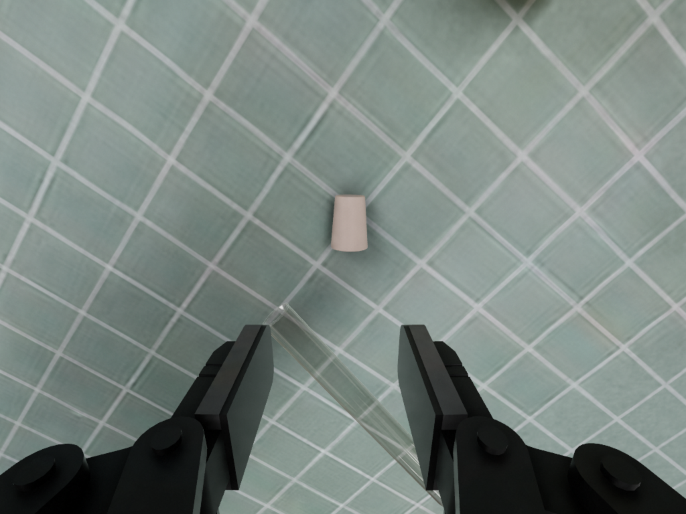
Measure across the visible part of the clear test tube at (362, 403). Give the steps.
Physical size ≈ 1.8 cm
Edge pixels: (351, 415), (372, 394)
Size in the image = √((372 − 351)² + (415 − 394)²) = 30 px
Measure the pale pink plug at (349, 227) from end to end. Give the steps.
Physical size ≈ 2.8 cm
Edge pixels: (349, 194), (349, 251)
Size in the image = 251 − 194 = 57 px
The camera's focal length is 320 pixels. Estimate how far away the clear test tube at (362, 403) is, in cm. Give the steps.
Distance = focal length × physical size ÷ size in the image = 320 × 1.8 ÷ 30 = 19.2 cm
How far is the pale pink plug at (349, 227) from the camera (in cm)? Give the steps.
Distance = focal length × physical size ÷ size in the image = 320 × 2.8 ÷ 57 = 15.7 cm
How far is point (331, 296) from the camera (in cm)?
19.3
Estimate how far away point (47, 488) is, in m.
0.050
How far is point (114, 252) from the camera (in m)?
0.184
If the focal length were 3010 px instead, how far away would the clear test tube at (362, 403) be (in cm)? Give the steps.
Distance = focal length × physical size ÷ size in the image = 3010 × 1.8 ÷ 30 = 180.6 cm
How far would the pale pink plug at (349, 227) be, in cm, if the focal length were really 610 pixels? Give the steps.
Distance = focal length × physical size ÷ size in the image = 610 × 2.8 ÷ 57 = 30.0 cm
